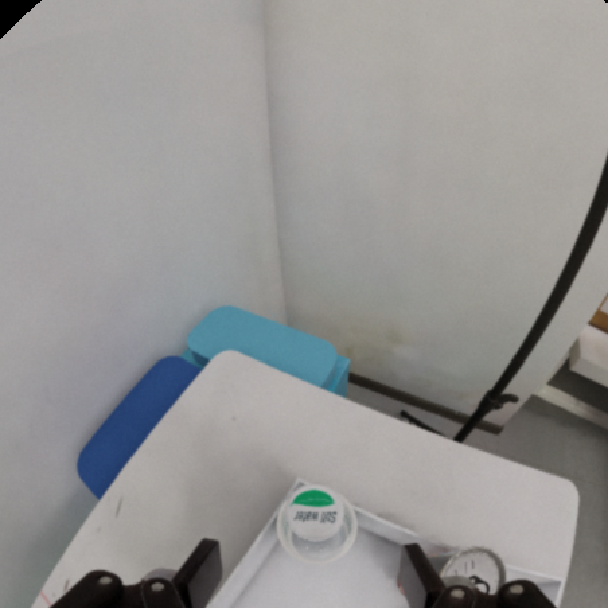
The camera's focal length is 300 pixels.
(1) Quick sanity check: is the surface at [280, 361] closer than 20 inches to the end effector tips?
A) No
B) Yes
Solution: B)
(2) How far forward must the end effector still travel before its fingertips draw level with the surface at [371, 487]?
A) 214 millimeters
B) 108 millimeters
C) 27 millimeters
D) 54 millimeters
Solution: A)
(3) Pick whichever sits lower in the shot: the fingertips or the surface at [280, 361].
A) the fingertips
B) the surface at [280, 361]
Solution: A)
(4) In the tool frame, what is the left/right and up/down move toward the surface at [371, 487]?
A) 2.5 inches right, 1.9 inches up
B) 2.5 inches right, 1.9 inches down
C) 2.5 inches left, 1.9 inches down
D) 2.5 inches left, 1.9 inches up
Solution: B)
